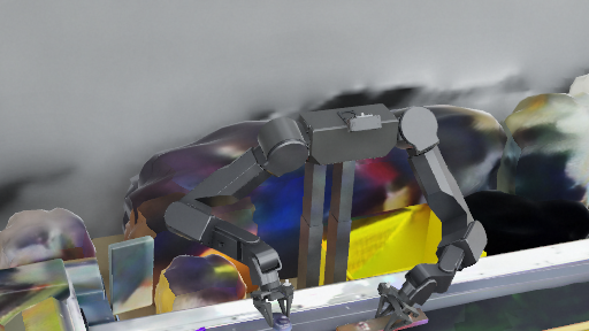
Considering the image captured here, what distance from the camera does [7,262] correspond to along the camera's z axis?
366.7 cm

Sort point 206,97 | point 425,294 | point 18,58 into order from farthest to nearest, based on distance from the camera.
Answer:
point 206,97, point 18,58, point 425,294

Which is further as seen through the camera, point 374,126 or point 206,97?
point 206,97

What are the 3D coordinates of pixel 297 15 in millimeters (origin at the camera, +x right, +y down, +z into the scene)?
(12, -652, 4415)

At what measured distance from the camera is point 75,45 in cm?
413.2

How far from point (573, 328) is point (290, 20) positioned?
206.3 centimetres

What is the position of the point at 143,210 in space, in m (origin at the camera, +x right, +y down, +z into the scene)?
(-0.605, 0.182, 4.065)

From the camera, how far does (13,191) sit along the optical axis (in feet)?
14.251

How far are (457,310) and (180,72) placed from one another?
1907mm

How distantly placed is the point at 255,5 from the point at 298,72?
396 millimetres

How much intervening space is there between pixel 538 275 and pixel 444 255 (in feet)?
1.494

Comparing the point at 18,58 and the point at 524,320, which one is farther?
the point at 18,58

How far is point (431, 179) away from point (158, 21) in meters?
1.713

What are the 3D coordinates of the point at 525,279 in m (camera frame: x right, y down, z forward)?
(0.699, 0.347, 3.081)

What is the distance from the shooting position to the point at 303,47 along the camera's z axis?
4.500 meters

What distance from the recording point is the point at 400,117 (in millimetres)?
2904

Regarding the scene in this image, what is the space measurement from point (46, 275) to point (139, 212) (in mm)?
1389

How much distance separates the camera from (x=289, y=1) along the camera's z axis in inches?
172.08

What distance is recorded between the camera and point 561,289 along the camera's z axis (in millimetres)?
3036

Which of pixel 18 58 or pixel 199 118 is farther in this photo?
pixel 199 118

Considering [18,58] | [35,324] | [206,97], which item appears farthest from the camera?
[206,97]

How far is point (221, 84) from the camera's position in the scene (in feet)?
14.588

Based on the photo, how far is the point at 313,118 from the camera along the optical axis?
2.856 meters
